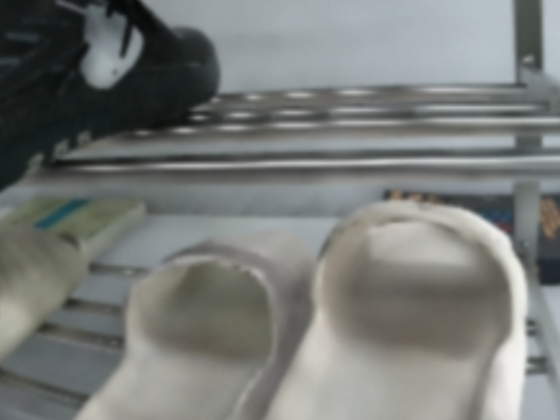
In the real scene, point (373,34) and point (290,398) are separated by 48 centimeters, point to point.
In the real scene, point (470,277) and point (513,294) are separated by 9 centimeters, point to point.
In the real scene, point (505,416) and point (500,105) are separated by 15 centimeters, point to point.
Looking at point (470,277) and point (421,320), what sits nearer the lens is point (421,320).
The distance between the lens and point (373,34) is 54 centimeters.
